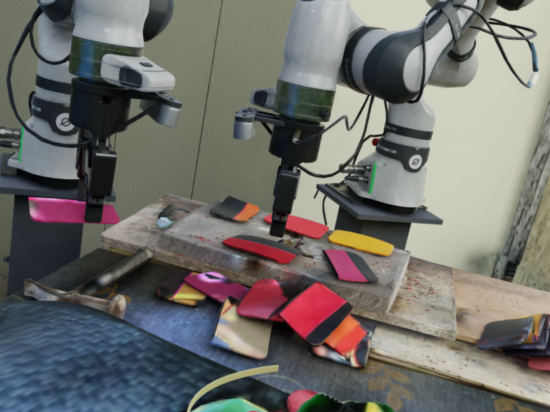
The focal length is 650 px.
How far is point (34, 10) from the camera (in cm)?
218.1
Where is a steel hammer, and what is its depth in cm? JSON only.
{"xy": [105, 280], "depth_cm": 87.8}
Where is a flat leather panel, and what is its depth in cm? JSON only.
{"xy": [343, 270], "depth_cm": 100.1}
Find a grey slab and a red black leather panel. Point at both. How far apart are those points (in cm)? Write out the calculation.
Grey slab: at (439, 302), depth ≈ 104.2 cm
Red black leather panel: at (314, 323), depth ≈ 84.8 cm
Gap in the image plane ≈ 21.4 cm
Depth gap = 104.2 - 84.8 = 19.4 cm
Total distance = √(gap in the image plane² + depth gap²) = √(21.4² + 19.4²) = 28.9 cm
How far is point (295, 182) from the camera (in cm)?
92.0
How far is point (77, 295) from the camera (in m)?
0.809
